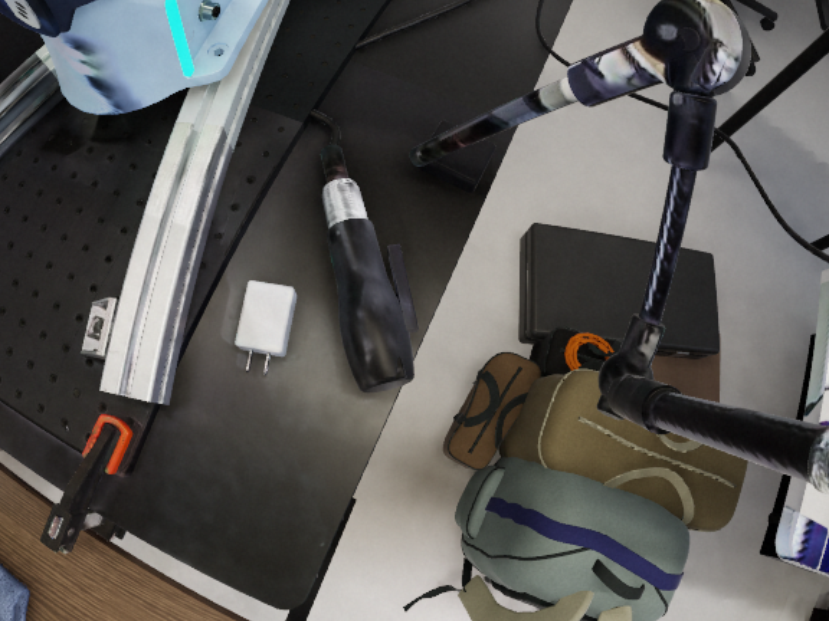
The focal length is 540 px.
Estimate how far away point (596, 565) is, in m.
0.718
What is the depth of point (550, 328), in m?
1.064
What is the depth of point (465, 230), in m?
0.411
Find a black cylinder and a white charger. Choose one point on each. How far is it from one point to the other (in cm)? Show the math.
Black cylinder: pixel (373, 352), depth: about 34.1 cm
White charger: pixel (259, 306), depth: about 36.2 cm
Gap across the image: about 8.7 cm
Depth gap = 36.2 - 34.1 = 2.1 cm
Distance = sqrt(gap across the image^2 + depth gap^2) = sqrt(8.7^2 + 2.1^2) = 8.9 cm
